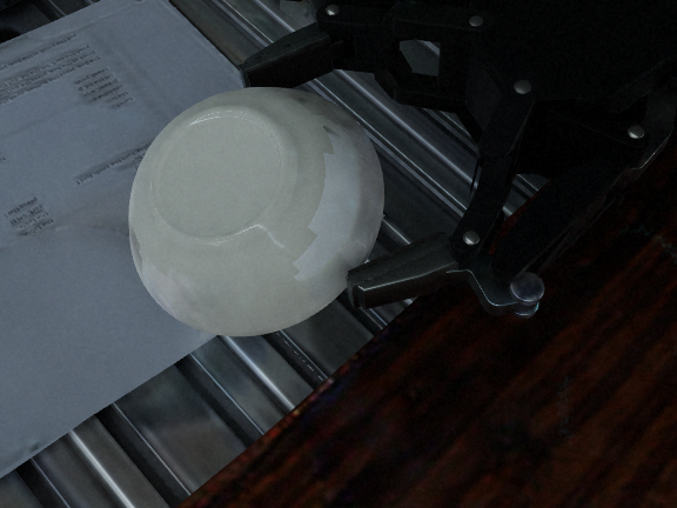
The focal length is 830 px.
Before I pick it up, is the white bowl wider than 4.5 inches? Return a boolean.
False
